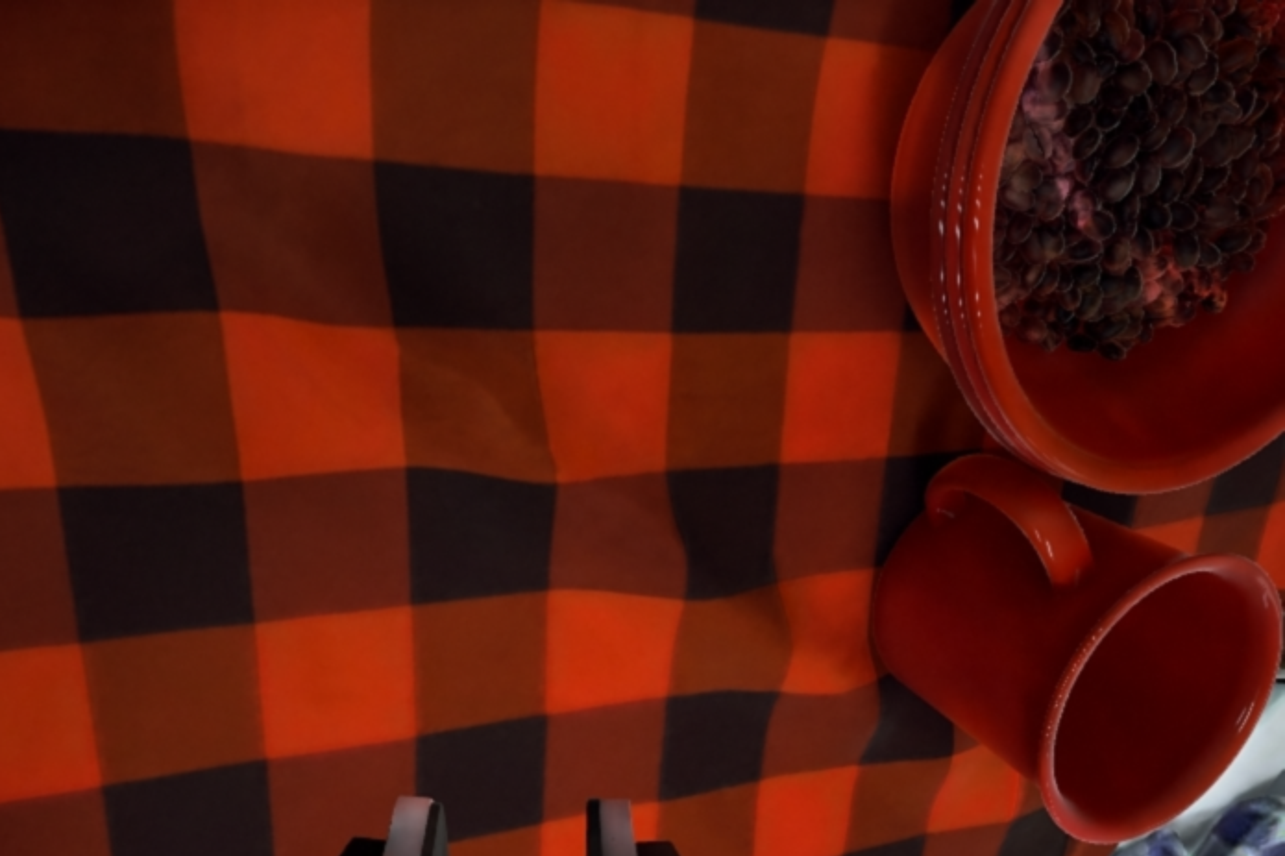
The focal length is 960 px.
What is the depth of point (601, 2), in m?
0.232
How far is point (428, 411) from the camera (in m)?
0.240
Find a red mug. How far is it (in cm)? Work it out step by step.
Position in the image: (1167, 633)
Edge pixels: (1018, 772), (1120, 525)
Apparent span = √((1120 − 1018)² + (772 − 525)²) = 267 px
Actual span ≈ 7.8 cm
Distance = focal length × actual span / apparent span = 960 × 7.8 / 267 = 28.0 cm
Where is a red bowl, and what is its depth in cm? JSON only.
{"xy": [1091, 422], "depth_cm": 27.8}
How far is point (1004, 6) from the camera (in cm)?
21.0
